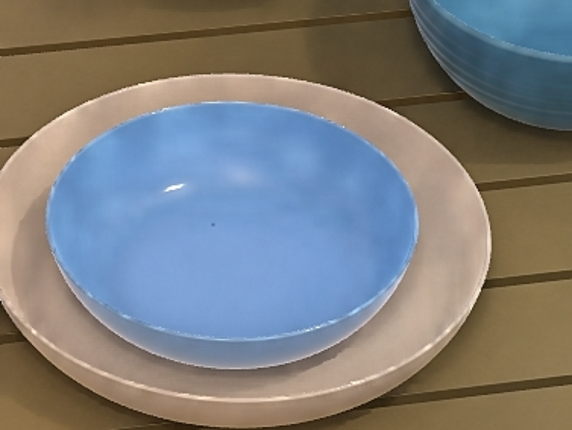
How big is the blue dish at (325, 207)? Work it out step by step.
Actual size ≈ 13.4 cm
Opposite edges: (47, 235), (418, 235)
Size in pixels = 418 − 47 = 371 px
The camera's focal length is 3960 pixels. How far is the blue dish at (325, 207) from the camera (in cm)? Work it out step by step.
Depth = focal length × actual size / size in pixels = 3960 × 13.4 / 371 = 143.0 cm
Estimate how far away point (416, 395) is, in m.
1.42
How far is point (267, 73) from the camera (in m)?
1.54
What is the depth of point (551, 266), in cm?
147.2
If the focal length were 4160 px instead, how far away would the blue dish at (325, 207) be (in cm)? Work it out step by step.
Depth = focal length × actual size / size in pixels = 4160 × 13.4 / 371 = 150.3 cm
